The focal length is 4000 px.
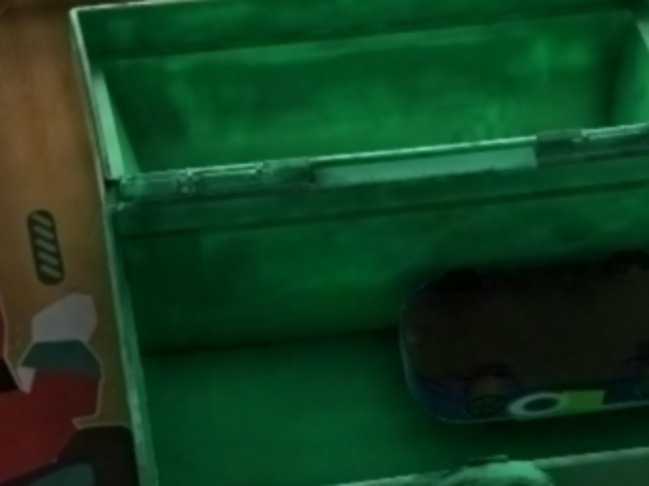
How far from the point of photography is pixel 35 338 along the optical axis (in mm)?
893

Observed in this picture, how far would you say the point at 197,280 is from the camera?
2.845ft

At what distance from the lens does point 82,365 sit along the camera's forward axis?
89.0cm

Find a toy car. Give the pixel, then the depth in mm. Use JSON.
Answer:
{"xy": [491, 348], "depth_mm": 867}

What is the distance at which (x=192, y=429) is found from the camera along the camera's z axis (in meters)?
0.879

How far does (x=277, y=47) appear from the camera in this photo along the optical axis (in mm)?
916

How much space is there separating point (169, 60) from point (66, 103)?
1.17 inches

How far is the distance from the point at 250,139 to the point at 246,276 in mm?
61

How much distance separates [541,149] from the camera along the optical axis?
854 millimetres

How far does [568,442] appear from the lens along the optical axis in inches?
34.70

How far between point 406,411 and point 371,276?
0.105 ft

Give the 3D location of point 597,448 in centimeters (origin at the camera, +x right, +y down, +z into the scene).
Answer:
(6.0, 4.5, 88.1)

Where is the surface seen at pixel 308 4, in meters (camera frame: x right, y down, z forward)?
(-0.004, -0.055, 0.916)

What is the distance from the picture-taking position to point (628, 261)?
87.9 centimetres

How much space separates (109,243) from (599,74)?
0.489ft
